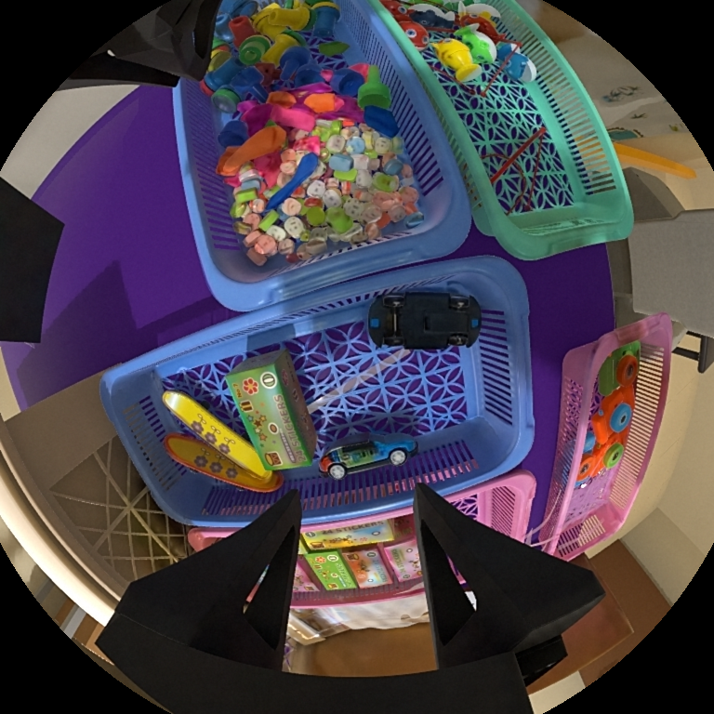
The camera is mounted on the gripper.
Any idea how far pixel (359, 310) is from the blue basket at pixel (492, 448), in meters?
0.125

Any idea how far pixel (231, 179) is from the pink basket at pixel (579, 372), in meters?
0.262

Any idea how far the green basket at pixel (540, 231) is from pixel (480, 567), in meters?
0.164

